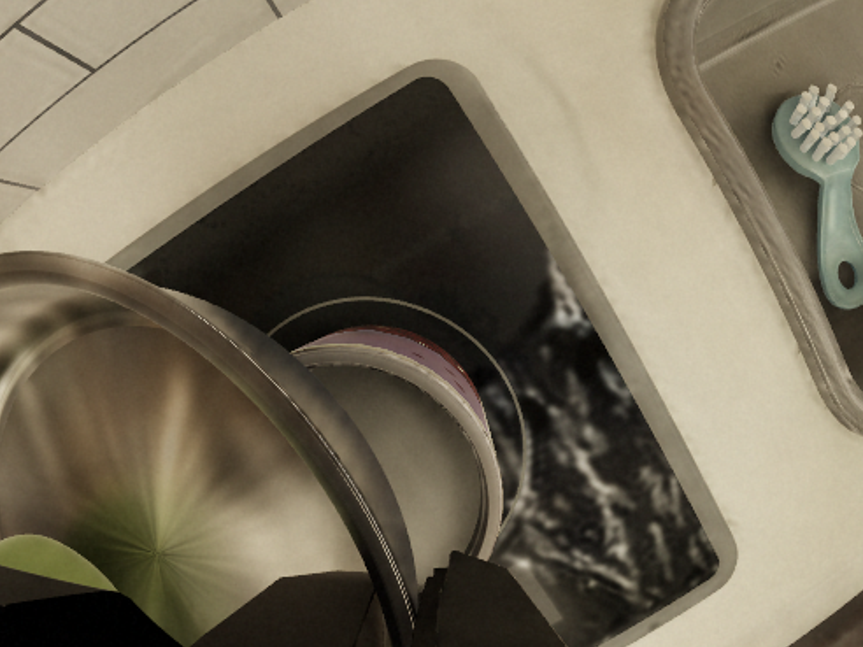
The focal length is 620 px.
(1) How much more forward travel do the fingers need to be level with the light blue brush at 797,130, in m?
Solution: approx. 0.16 m
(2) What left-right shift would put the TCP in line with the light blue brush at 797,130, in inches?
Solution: 6 in to the right
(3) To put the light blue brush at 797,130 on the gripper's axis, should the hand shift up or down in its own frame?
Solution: up
